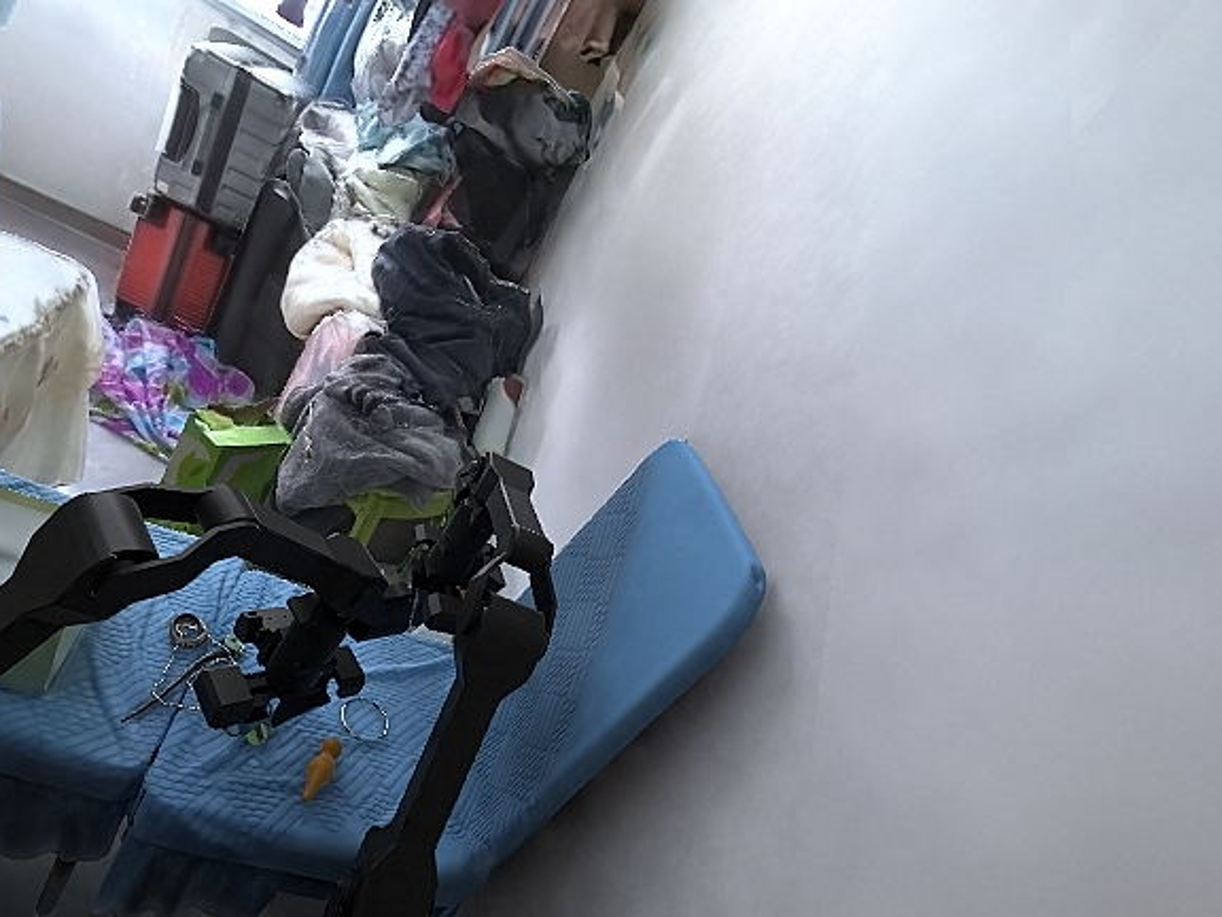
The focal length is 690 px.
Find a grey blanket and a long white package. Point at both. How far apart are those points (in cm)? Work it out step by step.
Grey blanket: pixel (382, 419), depth ≈ 131.1 cm
Long white package: pixel (505, 410), depth ≈ 161.0 cm
Gap across the image ≈ 22.9 cm
Depth gap = 161.0 - 131.1 = 29.9 cm
Total distance = √(gap across the image² + depth gap²) = √(22.9² + 29.9²) = 37.7 cm
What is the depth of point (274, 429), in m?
1.46
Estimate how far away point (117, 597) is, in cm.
47.9
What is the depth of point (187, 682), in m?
0.82
